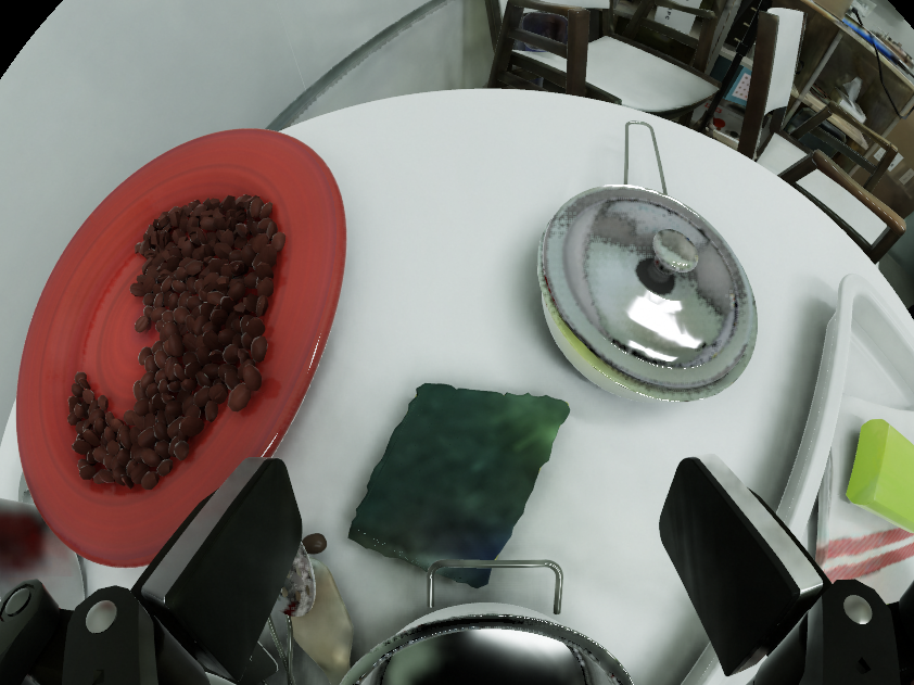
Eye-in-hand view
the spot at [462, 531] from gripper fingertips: 5.7 centimetres
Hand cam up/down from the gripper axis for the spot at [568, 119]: up
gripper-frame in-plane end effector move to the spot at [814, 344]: right by 19.5 centimetres, up by 0.4 centimetres
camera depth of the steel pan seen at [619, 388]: 14.2 centimetres
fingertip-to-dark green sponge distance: 5.6 centimetres
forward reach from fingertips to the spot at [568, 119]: 19.2 centimetres
